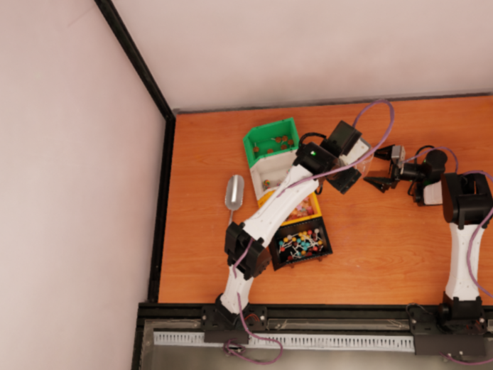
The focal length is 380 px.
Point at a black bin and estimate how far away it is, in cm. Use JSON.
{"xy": [280, 235], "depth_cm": 120.7}
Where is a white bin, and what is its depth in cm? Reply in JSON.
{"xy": [284, 162], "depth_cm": 127.6}
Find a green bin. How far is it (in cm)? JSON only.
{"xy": [276, 128], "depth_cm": 129.2}
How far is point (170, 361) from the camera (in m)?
1.164
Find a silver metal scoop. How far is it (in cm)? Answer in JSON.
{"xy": [234, 196], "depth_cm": 128.5}
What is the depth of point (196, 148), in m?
1.377
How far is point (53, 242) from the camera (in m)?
0.816
